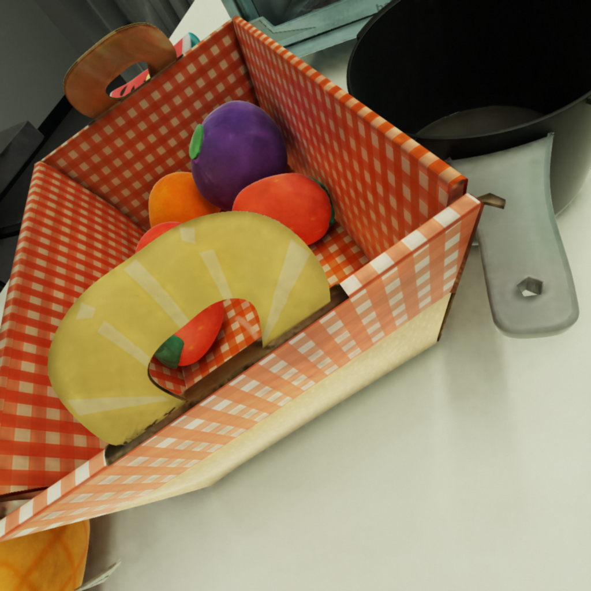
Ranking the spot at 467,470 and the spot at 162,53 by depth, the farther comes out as the spot at 162,53.
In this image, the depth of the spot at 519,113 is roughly 243 millimeters.
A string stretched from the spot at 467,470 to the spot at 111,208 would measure 297 millimeters.
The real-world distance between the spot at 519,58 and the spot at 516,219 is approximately 142 millimeters.
